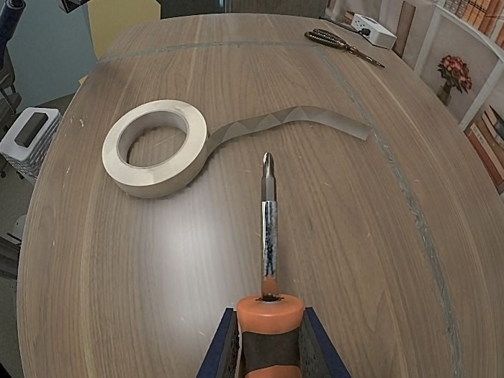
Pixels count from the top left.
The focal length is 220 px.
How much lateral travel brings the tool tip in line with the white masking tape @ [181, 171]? Left: 7.5 cm
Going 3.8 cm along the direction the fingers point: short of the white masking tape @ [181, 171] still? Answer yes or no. Yes
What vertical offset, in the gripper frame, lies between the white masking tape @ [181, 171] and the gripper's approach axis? Up: 9.1 cm
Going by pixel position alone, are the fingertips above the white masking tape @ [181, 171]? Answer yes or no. No
